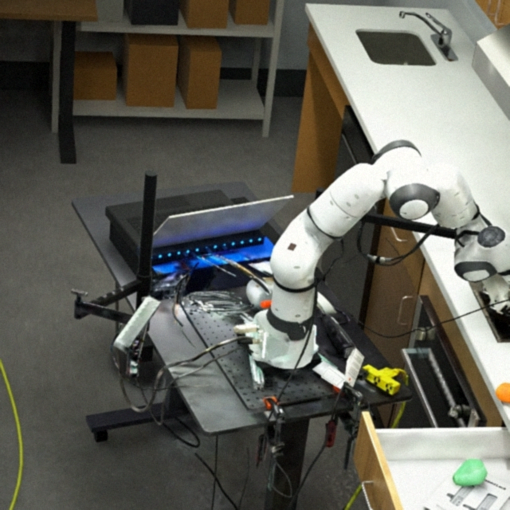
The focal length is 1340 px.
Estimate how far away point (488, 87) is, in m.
3.566
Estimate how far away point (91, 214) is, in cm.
419.2
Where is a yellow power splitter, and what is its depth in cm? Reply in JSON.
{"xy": [384, 379], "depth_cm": 353.1}
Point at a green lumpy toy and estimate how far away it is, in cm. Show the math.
Location: (474, 473)
Opposite edges: (459, 485), (482, 462)
Apparent size = √((482 - 459)² + (485 - 462)²) = 33 px
Real size ≈ 8.1 cm
Distance = focal length × real size / apparent size = 1340 × 8.1 / 33 = 328.9 cm
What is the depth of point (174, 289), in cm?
380.6
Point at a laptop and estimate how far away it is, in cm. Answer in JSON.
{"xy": [213, 210], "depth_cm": 363.3}
